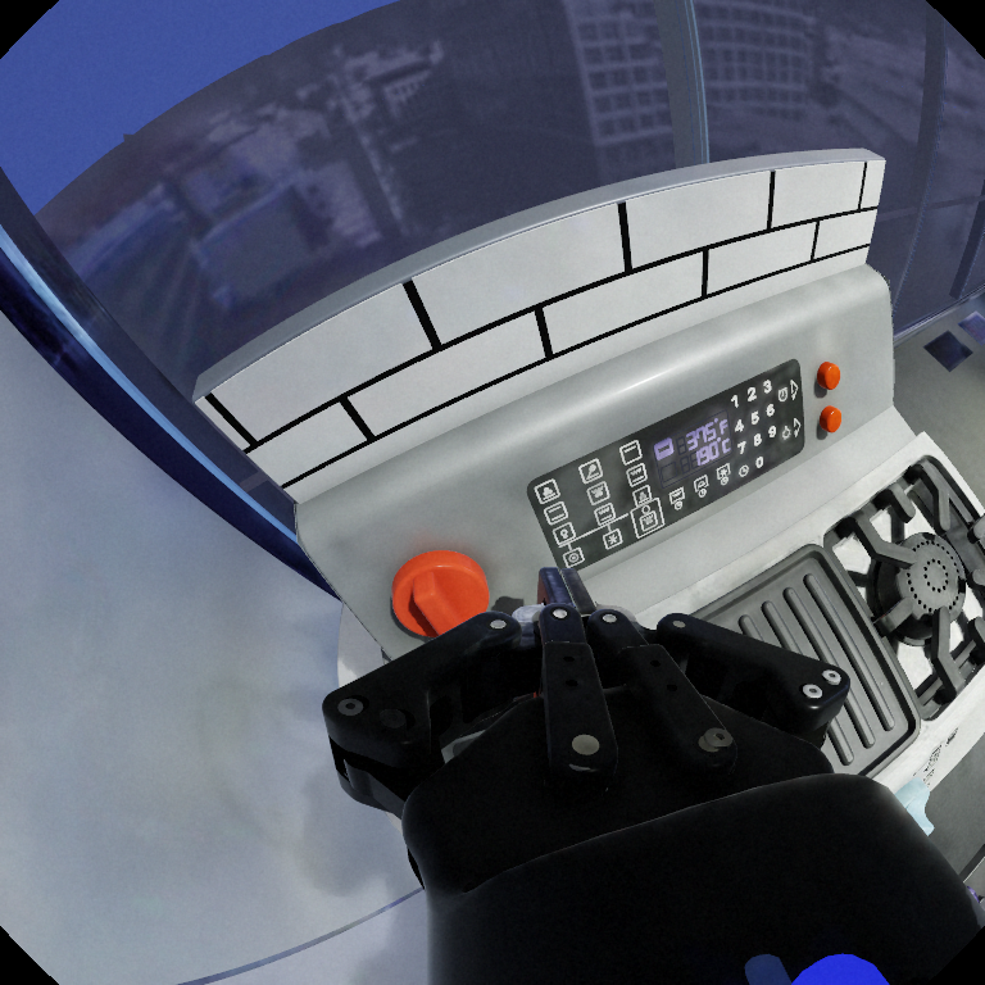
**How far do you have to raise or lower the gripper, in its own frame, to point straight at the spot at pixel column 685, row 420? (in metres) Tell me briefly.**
You'd move 0.063m up.

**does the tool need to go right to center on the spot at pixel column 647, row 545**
Yes.

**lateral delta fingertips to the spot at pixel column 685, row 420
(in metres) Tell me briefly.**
My estimate is 0.063m to the right.

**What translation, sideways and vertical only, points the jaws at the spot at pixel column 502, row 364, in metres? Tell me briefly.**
0.021m to the left and 0.084m up, then it's aligned.

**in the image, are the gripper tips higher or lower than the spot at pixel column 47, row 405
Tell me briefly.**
In the image, the gripper tips appear lower than the spot at pixel column 47, row 405.

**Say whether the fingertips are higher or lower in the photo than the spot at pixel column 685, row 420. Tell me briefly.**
The fingertips are lower in the photo.

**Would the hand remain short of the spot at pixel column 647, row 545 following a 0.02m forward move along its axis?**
Yes.

